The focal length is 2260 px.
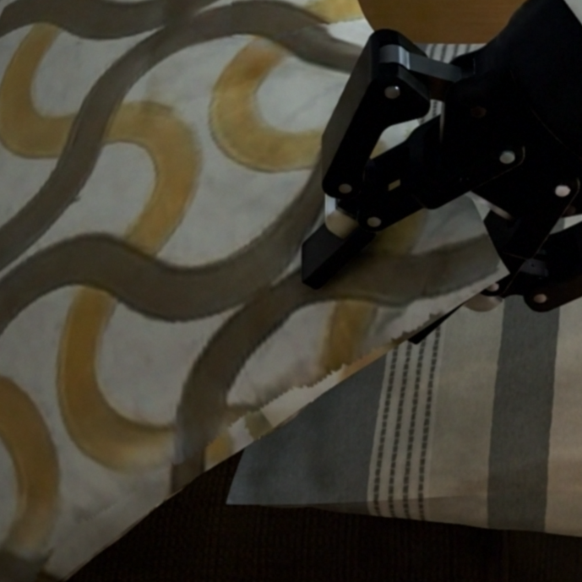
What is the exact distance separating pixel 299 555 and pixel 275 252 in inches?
11.58

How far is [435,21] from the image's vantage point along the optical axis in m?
2.349

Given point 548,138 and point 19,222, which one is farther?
point 19,222

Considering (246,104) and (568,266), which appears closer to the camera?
(568,266)

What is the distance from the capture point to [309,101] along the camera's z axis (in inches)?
35.42

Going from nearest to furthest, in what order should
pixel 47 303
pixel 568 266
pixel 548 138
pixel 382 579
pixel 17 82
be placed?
pixel 548 138, pixel 568 266, pixel 47 303, pixel 17 82, pixel 382 579

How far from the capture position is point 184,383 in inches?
33.74

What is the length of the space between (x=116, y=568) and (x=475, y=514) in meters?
0.198

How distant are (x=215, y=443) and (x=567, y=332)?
0.228m

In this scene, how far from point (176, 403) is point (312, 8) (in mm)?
190

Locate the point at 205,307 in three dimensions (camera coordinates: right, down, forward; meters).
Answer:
(-0.033, 0.006, 0.862)

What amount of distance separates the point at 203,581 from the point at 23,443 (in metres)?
0.230

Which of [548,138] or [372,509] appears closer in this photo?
[548,138]

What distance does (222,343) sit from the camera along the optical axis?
851 mm

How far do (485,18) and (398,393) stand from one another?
1.376 meters

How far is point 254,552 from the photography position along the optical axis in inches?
43.82

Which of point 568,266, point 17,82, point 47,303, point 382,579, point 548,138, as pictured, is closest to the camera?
point 548,138

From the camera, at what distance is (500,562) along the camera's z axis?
44.30 inches

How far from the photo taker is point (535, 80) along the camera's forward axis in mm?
748

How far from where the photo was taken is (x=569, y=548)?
45.64 inches

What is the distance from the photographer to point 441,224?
82.2 centimetres

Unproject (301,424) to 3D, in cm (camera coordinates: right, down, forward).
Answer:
(0.5, 6.1, 103.2)

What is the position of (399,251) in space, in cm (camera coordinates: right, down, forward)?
(4.0, -1.5, 82.5)
